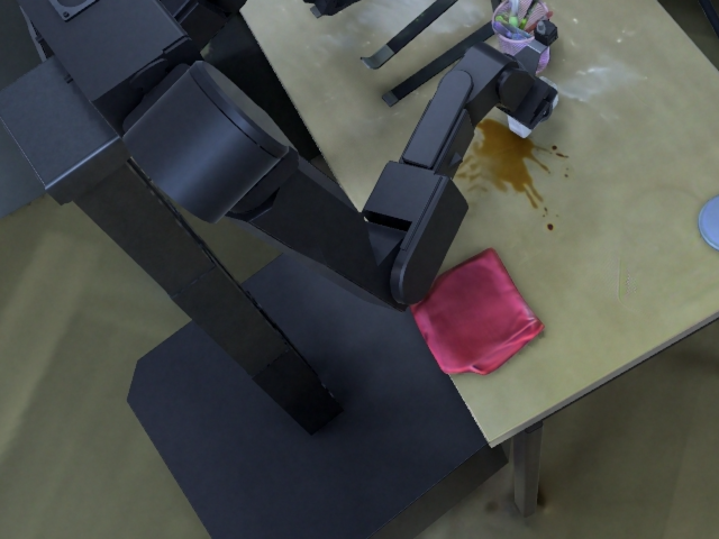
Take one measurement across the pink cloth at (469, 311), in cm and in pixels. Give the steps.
Real size ≈ 16.6 cm
Edges: (443, 271), (503, 363)
Apparent size = √((503 − 443)² + (363 − 271)²) = 110 px
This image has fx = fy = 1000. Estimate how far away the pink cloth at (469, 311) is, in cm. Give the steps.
Depth = focal length × real size ÷ apparent size = 1000 × 16.6 ÷ 110 = 150.9 cm
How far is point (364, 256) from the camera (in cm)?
116.5
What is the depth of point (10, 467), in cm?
230.2
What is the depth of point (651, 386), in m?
2.12
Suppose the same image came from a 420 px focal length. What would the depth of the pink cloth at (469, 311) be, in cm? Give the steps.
Depth = focal length × real size ÷ apparent size = 420 × 16.6 ÷ 110 = 63.4 cm
